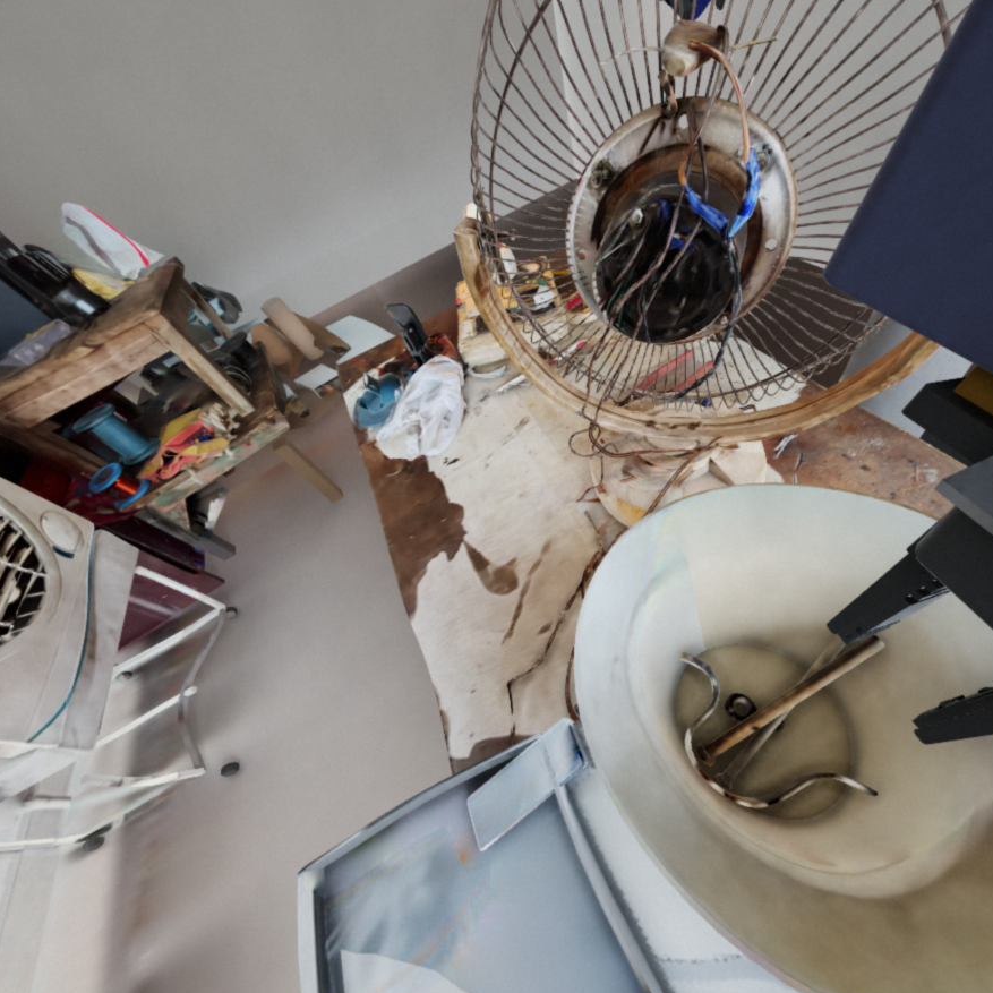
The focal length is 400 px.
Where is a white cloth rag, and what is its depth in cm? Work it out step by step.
Position in the image: (422, 422)
Endpoints: (399, 460), (460, 363)
Apparent span = sqrt((460 - 399)**2 + (460 - 363)**2) = 115 px
True span ~ 21.0 cm
Depth = focal length * true span / apparent span = 400 * 21.0 / 115 = 73.0 cm
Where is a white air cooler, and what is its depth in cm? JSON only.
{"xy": [41, 686], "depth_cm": 87.3}
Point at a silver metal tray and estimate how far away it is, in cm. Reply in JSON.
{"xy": [490, 858], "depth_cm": 18.5}
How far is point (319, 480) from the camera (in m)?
1.72
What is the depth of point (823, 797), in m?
0.17
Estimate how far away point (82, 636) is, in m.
0.99
